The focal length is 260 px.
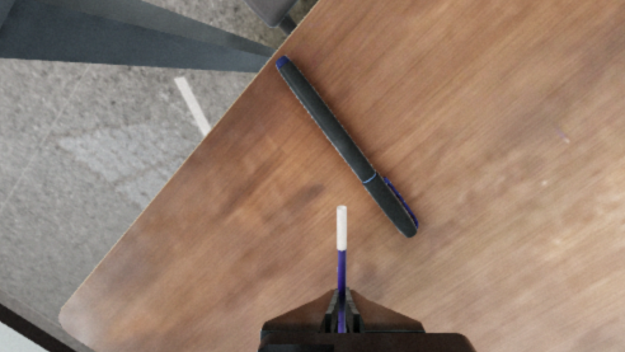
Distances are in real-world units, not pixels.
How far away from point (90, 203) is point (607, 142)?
5.031ft

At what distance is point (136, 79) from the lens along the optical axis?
0.979 meters

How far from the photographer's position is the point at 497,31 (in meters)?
0.137

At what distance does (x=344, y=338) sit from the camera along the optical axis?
87 millimetres

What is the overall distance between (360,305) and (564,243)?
176 millimetres

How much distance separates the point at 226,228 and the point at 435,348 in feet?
0.573

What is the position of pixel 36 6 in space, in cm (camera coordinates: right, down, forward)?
(-19.9, -12.6, 21.0)

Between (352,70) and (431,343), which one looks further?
(352,70)

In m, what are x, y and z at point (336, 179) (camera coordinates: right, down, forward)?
(0.020, 0.002, 0.189)

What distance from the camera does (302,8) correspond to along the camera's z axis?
31.32 inches

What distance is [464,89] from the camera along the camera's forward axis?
5.96 inches

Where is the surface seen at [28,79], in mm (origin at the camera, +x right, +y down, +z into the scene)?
(-1003, -357, 1051)

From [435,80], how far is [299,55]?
88 millimetres

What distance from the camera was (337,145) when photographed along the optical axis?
0.167 m

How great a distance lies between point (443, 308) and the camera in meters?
0.214

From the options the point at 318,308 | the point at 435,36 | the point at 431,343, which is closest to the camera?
the point at 431,343

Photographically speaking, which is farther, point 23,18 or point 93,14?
point 93,14

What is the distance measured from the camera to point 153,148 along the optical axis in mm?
1069

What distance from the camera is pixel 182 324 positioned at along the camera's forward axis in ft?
0.878

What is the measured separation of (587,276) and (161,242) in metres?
0.339

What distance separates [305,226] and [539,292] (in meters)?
0.194

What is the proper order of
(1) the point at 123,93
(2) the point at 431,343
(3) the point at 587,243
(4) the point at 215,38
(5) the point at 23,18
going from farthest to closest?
(1) the point at 123,93, (4) the point at 215,38, (5) the point at 23,18, (3) the point at 587,243, (2) the point at 431,343

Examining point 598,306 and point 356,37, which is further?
point 598,306
